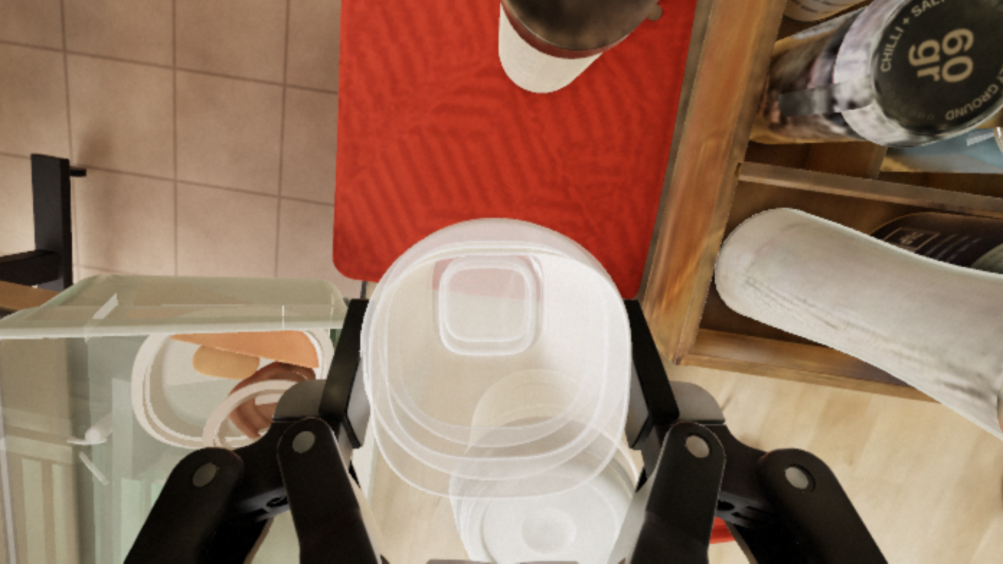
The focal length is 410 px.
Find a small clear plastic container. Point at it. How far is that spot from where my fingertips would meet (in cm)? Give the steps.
Where the fingertips would meet: pixel (493, 297), depth ≈ 13.7 cm
Small clear plastic container: pixel (450, 406), depth ≈ 13.6 cm
Ahead = object depth − fingertip depth = 13.6 − 13.7 = -0.1 cm
Right of the fingertips ≈ -1.4 cm
Down from the fingertips ≈ 3.7 cm
Straight-line distance = √(ahead² + right² + down²) = √((-0.1)² + (-1.4)² + 3.7²) = 4.0 cm
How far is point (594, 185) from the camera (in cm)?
23.3
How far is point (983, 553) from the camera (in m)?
0.278
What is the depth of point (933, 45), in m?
0.132
